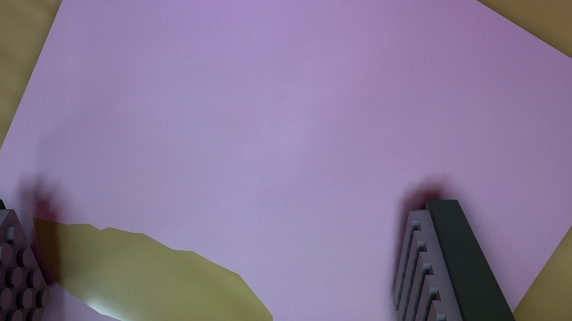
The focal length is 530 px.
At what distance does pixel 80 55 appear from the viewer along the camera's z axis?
88 millimetres

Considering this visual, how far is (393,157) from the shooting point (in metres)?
0.09

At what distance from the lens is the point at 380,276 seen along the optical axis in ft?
0.32

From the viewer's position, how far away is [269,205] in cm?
9.4

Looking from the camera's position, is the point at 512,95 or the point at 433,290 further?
the point at 512,95

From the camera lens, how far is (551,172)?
9.2 cm

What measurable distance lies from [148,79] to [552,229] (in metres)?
0.08

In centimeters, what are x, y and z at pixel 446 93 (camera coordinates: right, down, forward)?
(2.7, -1.1, 8.9)

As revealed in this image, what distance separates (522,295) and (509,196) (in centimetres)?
1.9

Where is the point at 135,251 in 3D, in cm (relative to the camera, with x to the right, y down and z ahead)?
(-2.7, 1.7, 9.7)

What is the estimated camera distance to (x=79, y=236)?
96mm

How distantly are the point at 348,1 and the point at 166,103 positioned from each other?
35 millimetres

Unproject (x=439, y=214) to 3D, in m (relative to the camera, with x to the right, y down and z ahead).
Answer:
(0.023, 0.008, 0.079)

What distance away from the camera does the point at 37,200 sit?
0.10 meters

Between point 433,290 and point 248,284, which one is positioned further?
point 248,284

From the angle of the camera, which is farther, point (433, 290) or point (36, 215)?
point (36, 215)

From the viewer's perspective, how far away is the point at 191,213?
0.10 meters

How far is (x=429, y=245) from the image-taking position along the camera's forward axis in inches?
2.95
